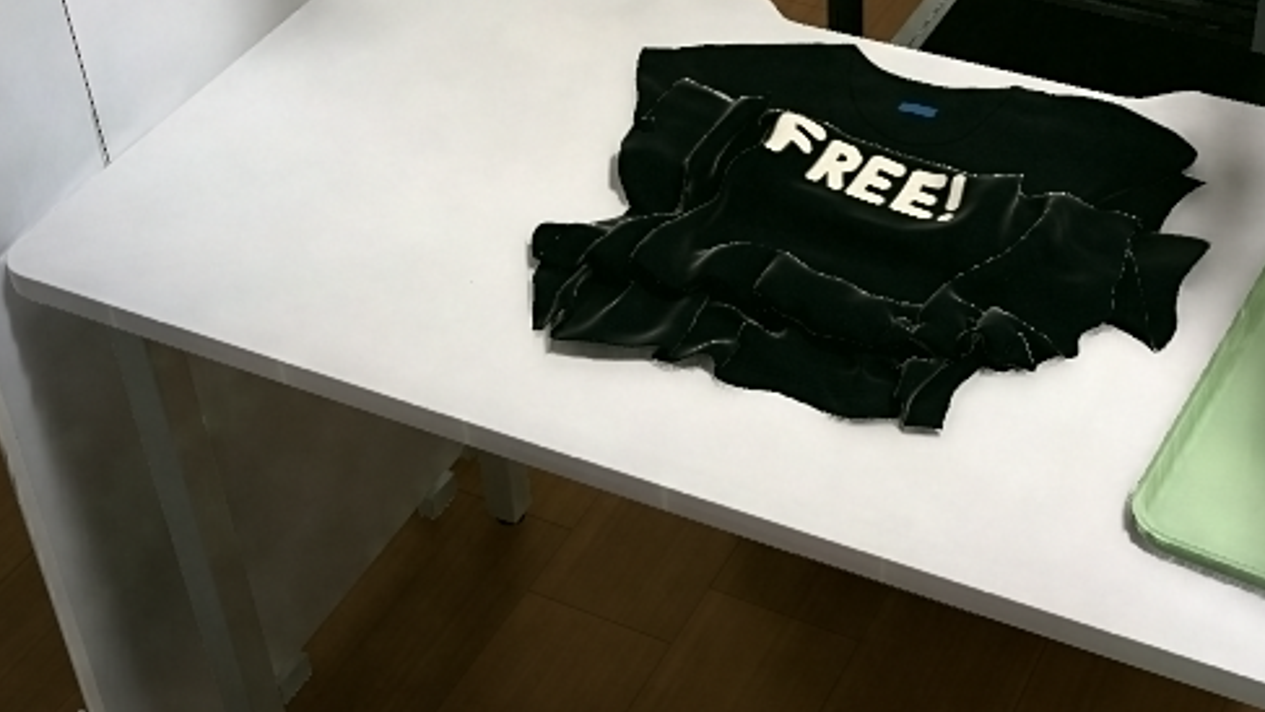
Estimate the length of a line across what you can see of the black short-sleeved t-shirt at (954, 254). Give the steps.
True size ~ 44.8 cm
Edges: (621, 181), (1176, 303)
Size in the image = sqrt((1176 - 621)**2 + (303 - 181)**2) = 568 px
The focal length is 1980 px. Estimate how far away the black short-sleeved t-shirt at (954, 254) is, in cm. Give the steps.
Depth = focal length * true size / size in the image = 1980 * 44.8 / 568 = 156.2 cm
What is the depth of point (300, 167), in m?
1.644
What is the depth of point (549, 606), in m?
2.237
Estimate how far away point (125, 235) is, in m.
1.577
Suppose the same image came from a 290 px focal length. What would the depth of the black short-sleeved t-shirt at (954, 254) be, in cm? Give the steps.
Depth = focal length * true size / size in the image = 290 * 44.8 / 568 = 22.9 cm
